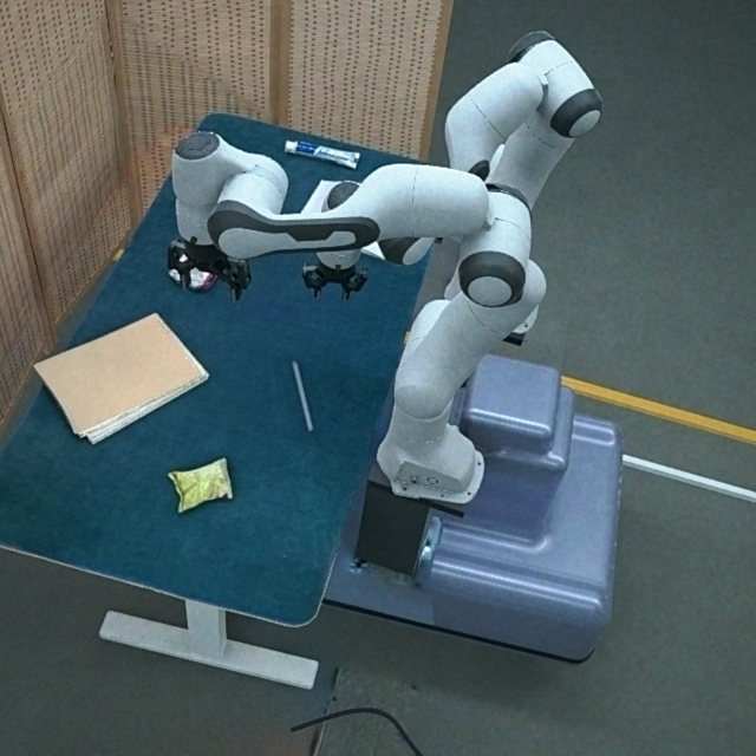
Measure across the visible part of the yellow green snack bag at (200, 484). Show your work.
True size ≈ 10.4 cm
Opposite edges: (178, 491), (229, 477)
Apparent size = √((229 − 178)² + (491 − 477)²) = 53 px
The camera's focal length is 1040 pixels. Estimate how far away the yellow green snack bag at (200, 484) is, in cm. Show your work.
Distance = focal length × true size ÷ apparent size = 1040 × 10.4 ÷ 53 = 204.1 cm
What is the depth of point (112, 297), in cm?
239.6
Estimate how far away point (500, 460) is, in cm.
230.1
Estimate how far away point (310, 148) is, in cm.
274.6
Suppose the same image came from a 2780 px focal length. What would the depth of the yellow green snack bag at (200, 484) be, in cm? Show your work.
Distance = focal length × true size ÷ apparent size = 2780 × 10.4 ÷ 53 = 545.5 cm
